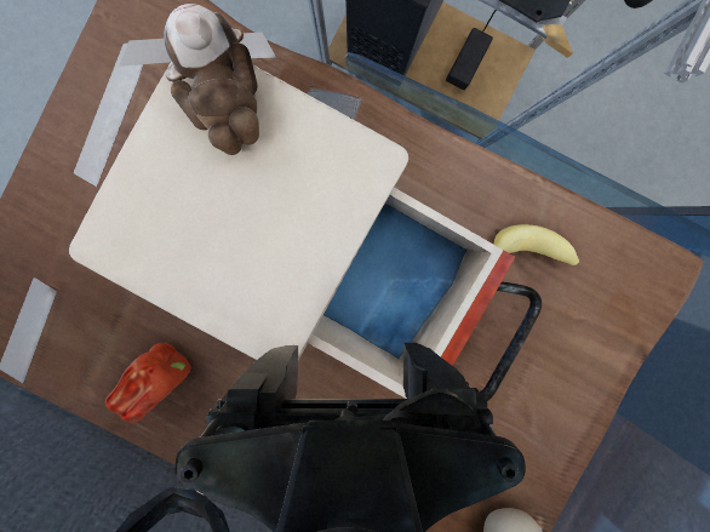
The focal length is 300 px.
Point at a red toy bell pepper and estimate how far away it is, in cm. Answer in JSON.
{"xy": [153, 376], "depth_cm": 24.4}
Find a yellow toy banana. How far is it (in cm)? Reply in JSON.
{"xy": [550, 244], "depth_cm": 25.8}
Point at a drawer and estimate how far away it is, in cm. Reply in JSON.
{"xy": [471, 302], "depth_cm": 19.5}
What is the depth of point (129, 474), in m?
0.262
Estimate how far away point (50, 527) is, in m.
0.208
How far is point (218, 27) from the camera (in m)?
0.146
